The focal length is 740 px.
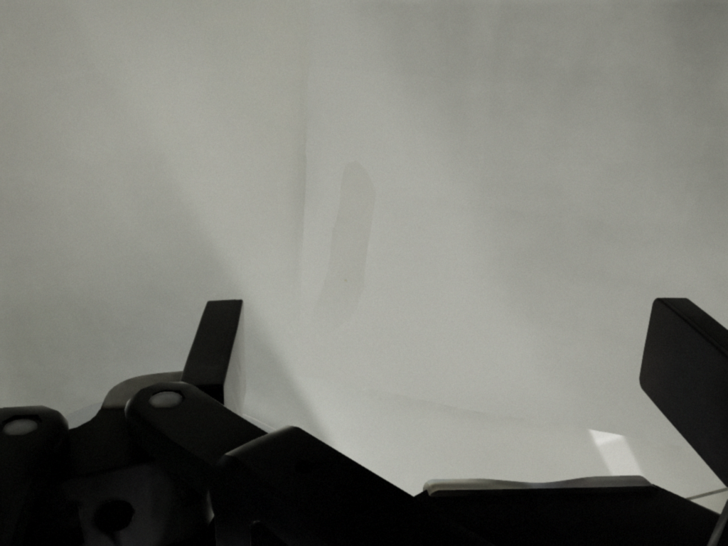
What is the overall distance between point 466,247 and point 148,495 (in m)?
0.199

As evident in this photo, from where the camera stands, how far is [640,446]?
30.0 cm

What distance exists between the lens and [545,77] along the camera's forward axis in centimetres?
25.7

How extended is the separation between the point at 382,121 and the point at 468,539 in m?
0.219

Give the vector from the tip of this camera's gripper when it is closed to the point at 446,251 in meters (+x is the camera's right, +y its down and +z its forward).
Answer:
(0.015, -0.019, 0.119)

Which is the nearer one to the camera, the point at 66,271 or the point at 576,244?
the point at 576,244

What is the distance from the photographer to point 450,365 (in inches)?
12.03

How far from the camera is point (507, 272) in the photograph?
0.934 feet

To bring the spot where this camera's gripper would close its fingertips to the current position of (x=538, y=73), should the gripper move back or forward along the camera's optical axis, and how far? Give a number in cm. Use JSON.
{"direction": "forward", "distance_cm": 8.8}

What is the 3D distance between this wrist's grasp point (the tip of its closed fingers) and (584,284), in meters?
0.124

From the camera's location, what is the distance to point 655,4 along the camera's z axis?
241 millimetres

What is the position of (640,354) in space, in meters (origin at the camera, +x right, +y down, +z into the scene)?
(0.106, 0.031, 0.285)

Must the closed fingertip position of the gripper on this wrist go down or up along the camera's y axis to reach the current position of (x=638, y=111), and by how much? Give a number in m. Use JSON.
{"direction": "up", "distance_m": 0.065}

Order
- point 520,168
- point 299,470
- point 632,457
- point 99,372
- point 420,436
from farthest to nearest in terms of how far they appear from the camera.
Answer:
point 99,372 > point 420,436 > point 632,457 > point 520,168 > point 299,470

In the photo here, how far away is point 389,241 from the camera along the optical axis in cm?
29.5

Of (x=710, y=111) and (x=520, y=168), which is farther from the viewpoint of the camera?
(x=520, y=168)

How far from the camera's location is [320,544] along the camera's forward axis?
76 mm

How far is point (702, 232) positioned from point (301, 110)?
152 millimetres

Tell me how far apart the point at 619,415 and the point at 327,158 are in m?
0.154

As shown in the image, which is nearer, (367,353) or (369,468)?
(367,353)

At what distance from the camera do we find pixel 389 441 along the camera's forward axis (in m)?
0.328

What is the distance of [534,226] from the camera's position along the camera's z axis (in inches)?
10.90

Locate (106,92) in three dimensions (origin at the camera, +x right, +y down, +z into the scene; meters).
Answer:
(-0.104, -0.073, 0.302)

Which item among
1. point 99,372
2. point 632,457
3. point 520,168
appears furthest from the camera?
point 99,372

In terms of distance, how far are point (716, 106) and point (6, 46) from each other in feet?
0.895

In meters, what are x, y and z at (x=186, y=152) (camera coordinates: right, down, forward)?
(-0.072, -0.049, 0.303)

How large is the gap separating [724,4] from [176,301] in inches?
9.41
